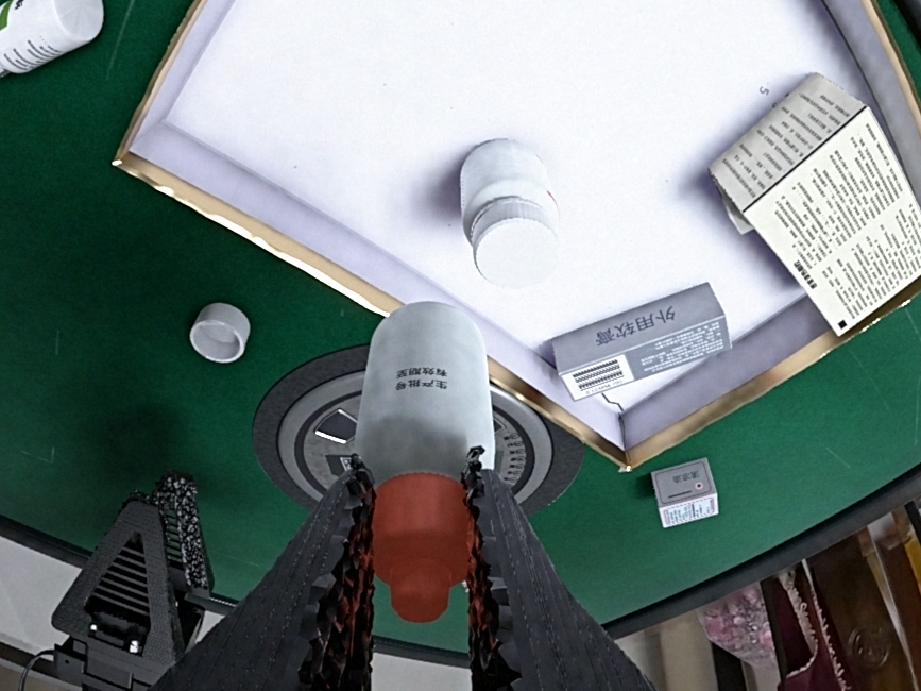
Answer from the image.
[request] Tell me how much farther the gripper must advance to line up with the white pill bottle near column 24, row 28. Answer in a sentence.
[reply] Along where the gripper points, the separation between its tips and the white pill bottle near column 24, row 28 is 4.9 inches.
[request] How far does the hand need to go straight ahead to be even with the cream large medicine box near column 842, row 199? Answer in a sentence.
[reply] In the gripper's forward direction, the gap from the tips to the cream large medicine box near column 842, row 199 measures 4.8 inches.
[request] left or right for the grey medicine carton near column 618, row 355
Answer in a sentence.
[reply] Relative to my fingers, the grey medicine carton is on my right.
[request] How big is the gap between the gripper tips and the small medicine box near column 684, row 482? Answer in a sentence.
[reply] The distance from the fingertips to the small medicine box near column 684, row 482 is 13.4 inches.
